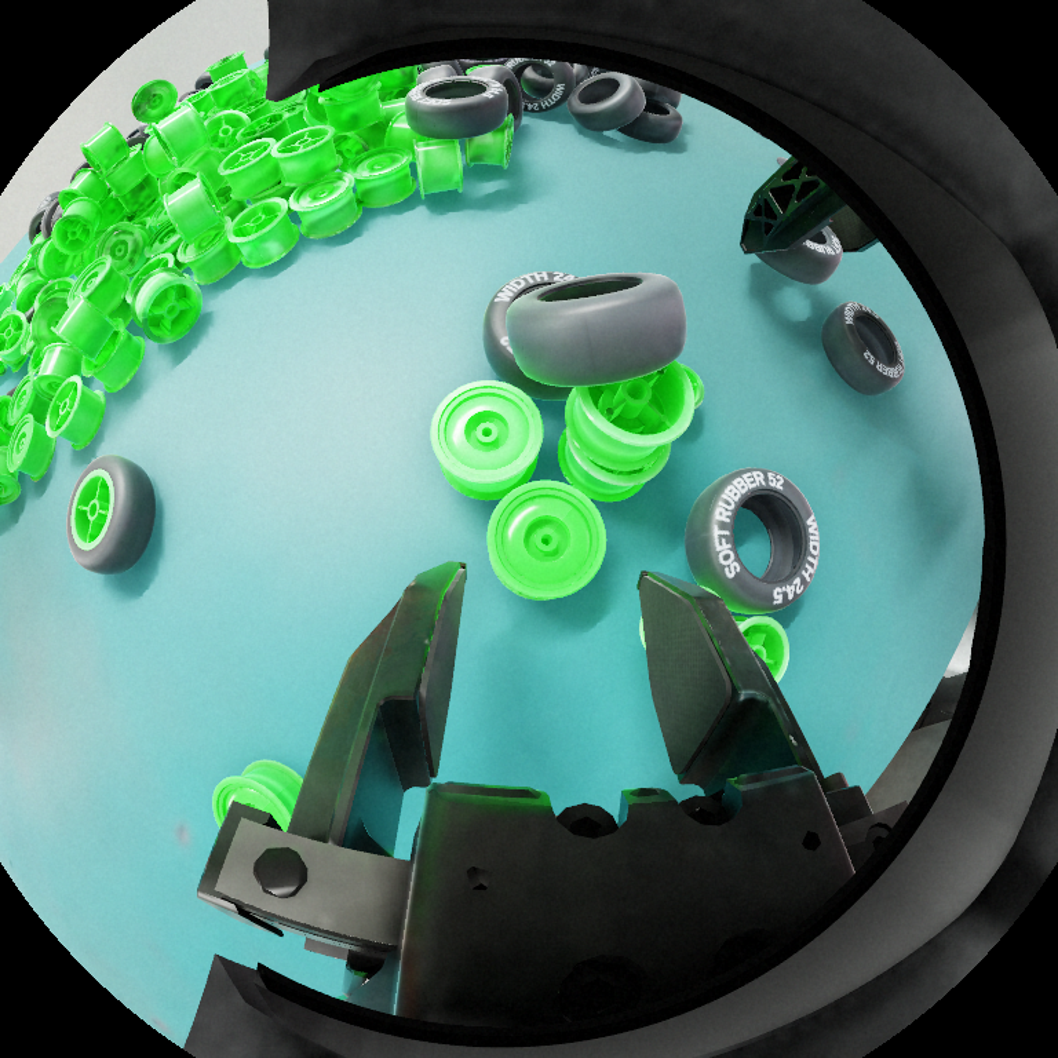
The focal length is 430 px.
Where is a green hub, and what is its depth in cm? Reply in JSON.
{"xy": [536, 520], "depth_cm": 12.5}
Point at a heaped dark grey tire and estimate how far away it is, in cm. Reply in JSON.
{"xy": [447, 95], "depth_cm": 14.0}
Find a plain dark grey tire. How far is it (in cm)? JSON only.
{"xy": [610, 316], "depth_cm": 8.7}
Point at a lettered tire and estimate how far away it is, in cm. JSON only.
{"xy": [780, 522], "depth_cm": 14.5}
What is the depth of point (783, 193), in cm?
11.0
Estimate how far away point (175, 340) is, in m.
0.145
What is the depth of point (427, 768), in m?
0.066
